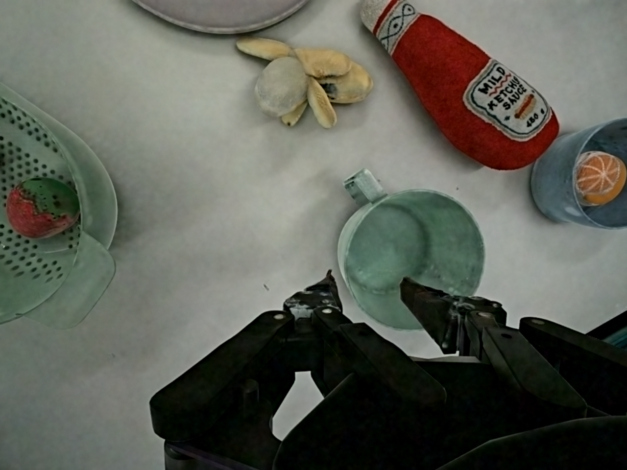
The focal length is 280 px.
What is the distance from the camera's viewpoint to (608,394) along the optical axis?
0.086 m

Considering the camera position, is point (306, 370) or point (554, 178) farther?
point (554, 178)

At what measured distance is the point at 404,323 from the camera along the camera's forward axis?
0.257 m

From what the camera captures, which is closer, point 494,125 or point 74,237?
point 494,125

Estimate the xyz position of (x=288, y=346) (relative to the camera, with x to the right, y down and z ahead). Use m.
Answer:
(-0.009, 0.040, 0.099)

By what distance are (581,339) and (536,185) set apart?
30.3 cm

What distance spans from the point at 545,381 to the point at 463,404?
1.8 centimetres

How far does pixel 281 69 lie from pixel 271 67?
0.010 metres

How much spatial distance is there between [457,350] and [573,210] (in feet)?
0.888

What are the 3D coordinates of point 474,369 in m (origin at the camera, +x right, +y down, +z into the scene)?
(0.045, 0.038, 0.078)

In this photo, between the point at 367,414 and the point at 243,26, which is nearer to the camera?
the point at 367,414

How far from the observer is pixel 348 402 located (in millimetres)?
64

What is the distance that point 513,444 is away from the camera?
0.027m

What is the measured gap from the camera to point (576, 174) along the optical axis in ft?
0.973

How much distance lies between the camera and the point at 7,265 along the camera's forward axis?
0.273m

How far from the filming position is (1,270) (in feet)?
0.873

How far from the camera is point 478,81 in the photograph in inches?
9.74

